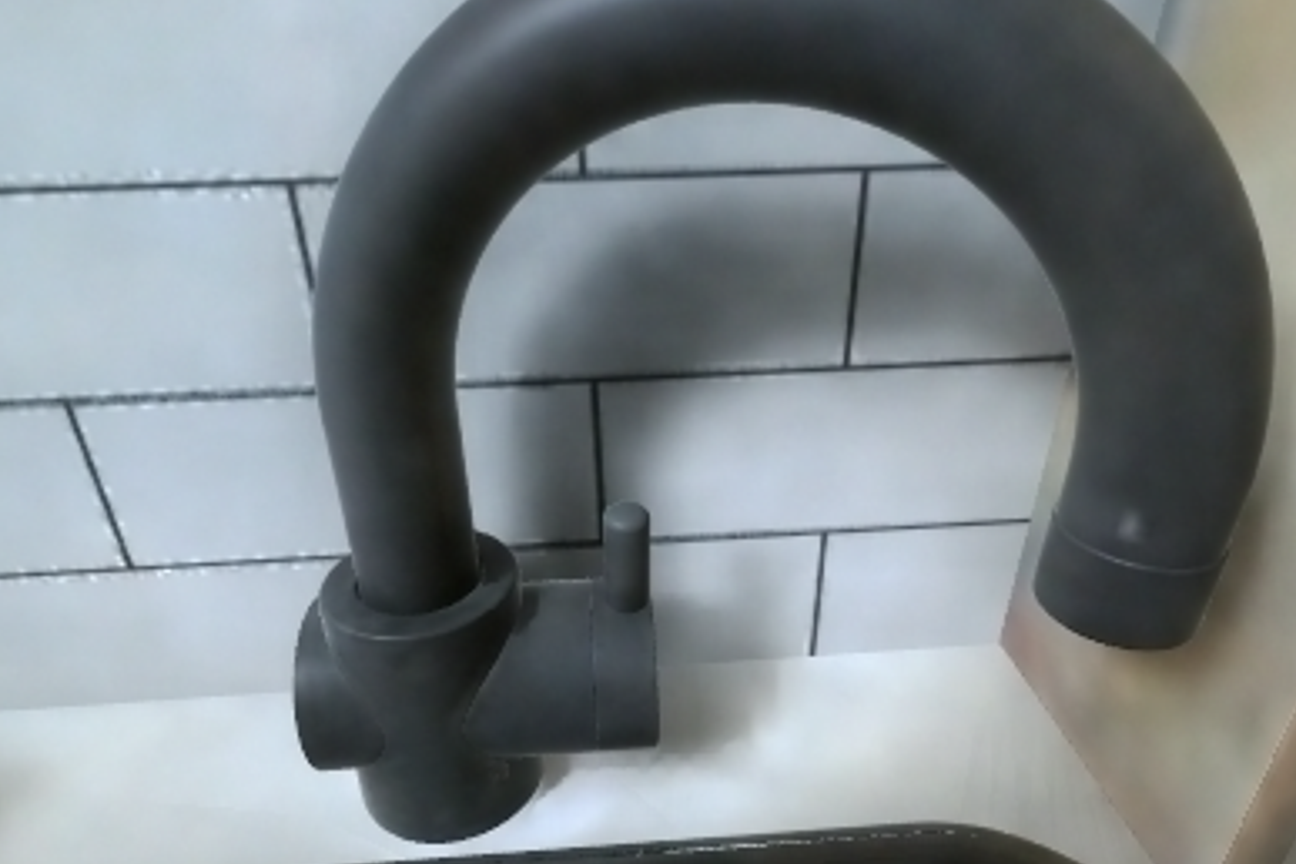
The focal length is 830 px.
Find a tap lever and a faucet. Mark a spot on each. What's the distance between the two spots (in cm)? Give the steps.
Tap lever: pixel (614, 614), depth ≈ 14.7 cm
Faucet: pixel (413, 714), depth ≈ 13.9 cm
Difference in the image plane ≈ 3.7 cm
Depth difference = 14.7 - 13.9 = 0.8 cm
Straight-line distance = √(difference in the image plane² + depth difference²) = √(3.7² + 0.8²) = 3.8 cm
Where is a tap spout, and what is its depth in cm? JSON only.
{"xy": [1190, 329], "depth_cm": 8.8}
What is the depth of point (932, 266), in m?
0.155
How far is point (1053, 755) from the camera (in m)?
0.170
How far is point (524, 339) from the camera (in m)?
0.156
